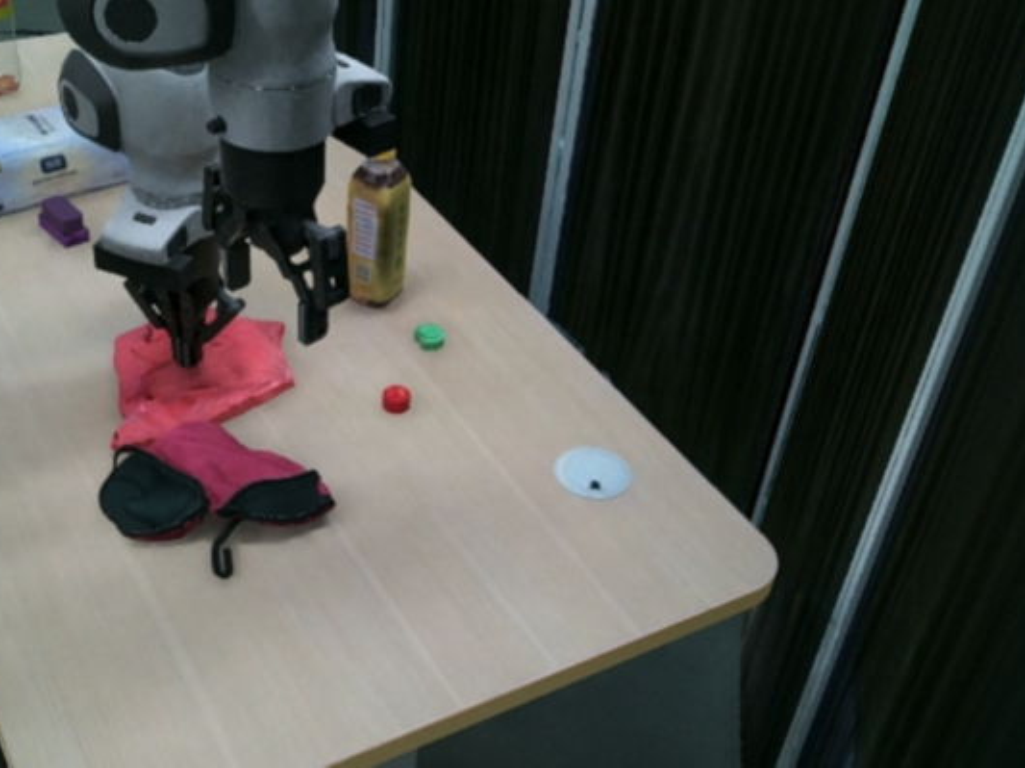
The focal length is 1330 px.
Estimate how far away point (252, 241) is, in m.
0.99
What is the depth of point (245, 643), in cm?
110.7
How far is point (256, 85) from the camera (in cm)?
86.6
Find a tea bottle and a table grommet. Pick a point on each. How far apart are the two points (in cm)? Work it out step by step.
Tea bottle: pixel (381, 266), depth: about 145.8 cm
Table grommet: pixel (593, 468), depth: about 130.9 cm
Difference across the image: about 30.2 cm
Depth difference = 145.8 - 130.9 = 14.9 cm
Total distance = sqrt(difference across the image^2 + depth difference^2) = sqrt(30.2^2 + 14.9^2) = 33.7 cm
